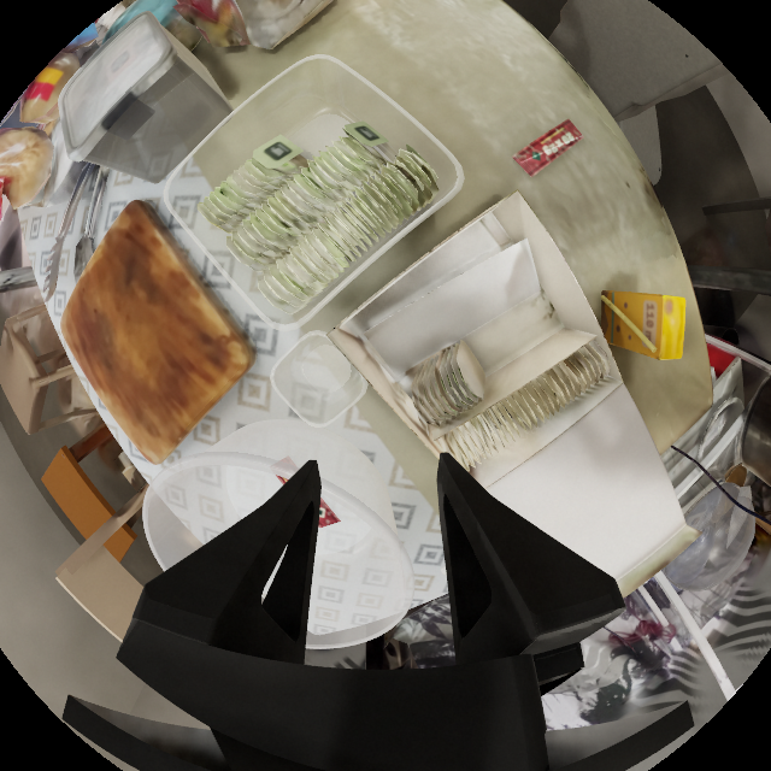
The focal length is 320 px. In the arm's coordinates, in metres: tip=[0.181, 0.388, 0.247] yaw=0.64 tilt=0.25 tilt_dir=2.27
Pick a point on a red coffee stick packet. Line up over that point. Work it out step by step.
Red coffee stick packet: pixel (551, 143)
Spot straight below the gripper: (384, 368)
Offset right in the picture ≈ 0.149 m
Offset up in the picture ≈ 0.209 m
Picture right, in the arm's axes = (cos(yaw), sin(yaw)) = (cos(0.64), sin(0.64)) = (0.802, 0.597)
Picture up, in the arm's axes = (-sin(yaw), cos(yaw)) = (-0.597, 0.802)
Move = offset right × picture right + offset up × picture up = 0.149 × (0.802, 0.597) + 0.209 × (-0.597, 0.802) = (-0.005, 0.257) m
New position = tip + move = (0.181, 0.388) + (-0.005, 0.257) = (0.176, 0.645) m
Distance to move = √((-0.005)² + 0.257²) = 0.257 m
Lined up to begin with (within 0.02 m)? 0.257 ≥ 0.02, so no
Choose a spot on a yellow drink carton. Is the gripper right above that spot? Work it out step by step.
Yellow drink carton: pixel (629, 317)
Spot straight below the gripper: (384, 368)
Offset right in the picture ≈ 0.202 m
Offset up in the picture ≈ 0.055 m
Picture right, in the arm's axes = (cos(yaw), sin(yaw)) = (cos(0.64), sin(0.64)) = (0.802, 0.597)
Picture up, in the arm's axes = (-sin(yaw), cos(yaw)) = (-0.597, 0.802)
Move = offset right × picture right + offset up × picture up = 0.202 × (0.802, 0.597) + 0.055 × (-0.597, 0.802) = (0.129, 0.165) m
New position = tip + move = (0.181, 0.388) + (0.129, 0.165) = (0.310, 0.553) m
Distance to move = √(0.129² + 0.165²) = 0.209 m
Lined up (within 0.02 m)? 0.209 ≥ 0.02, so no
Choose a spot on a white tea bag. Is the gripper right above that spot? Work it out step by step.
White tea bag: pixel (476, 374)
Spot straight below the gripper: (384, 368)
Offset right in the picture ≈ 0.071 m
Offset up in the picture ≈ 0.002 m
Picture right, in the arm's axes = (cos(yaw), sin(yaw)) = (cos(0.64), sin(0.64)) = (0.802, 0.597)
Picture up, in the arm's axes = (-sin(yaw), cos(yaw)) = (-0.597, 0.802)
Move = offset right × picture right + offset up × picture up = 0.071 × (0.802, 0.597) + 0.002 × (-0.597, 0.802) = (0.056, 0.044) m
New position = tip + move = (0.181, 0.388) + (0.056, 0.044) = (0.237, 0.432) m
Distance to move = √(0.056² + 0.044²) = 0.071 m
Lined up (within 0.02 m)? 0.071 ≥ 0.02, so no
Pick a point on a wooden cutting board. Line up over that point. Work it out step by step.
Wooden cutting board: pixel (159, 365)
Spot straight below the gripper: (384, 368)
Offset right in the picture ≈ -0.207 m
Offset up in the picture ≈ 0.011 m
Picture right, in the arm's axes = (cos(yaw), sin(yaw)) = (cos(0.64), sin(0.64)) = (0.802, 0.597)
Picture up, in the arm's axes = (-sin(yaw), cos(yaw)) = (-0.597, 0.802)
Move = offset right × picture right + offset up × picture up = -0.207 × (0.802, 0.597) + 0.011 × (-0.597, 0.802) = (-0.173, -0.115) m
New position = tip + move = (0.181, 0.388) + (-0.173, -0.115) = (0.008, 0.273) m
Distance to move = √((-0.173)² + (-0.115)²) = 0.208 m
Lined up to begin with (within 0.02 m)? 0.208 ≥ 0.02, so no
